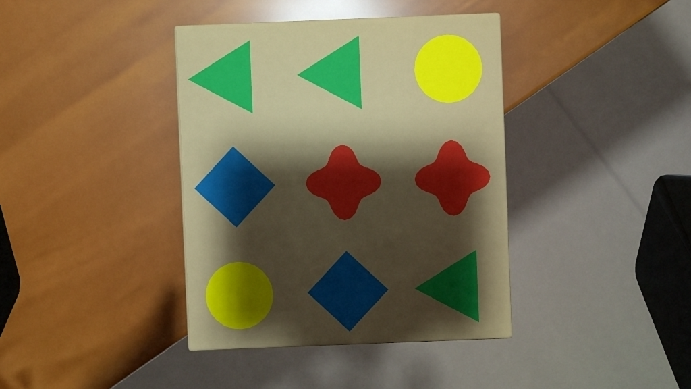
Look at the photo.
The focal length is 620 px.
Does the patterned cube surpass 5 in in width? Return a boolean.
False
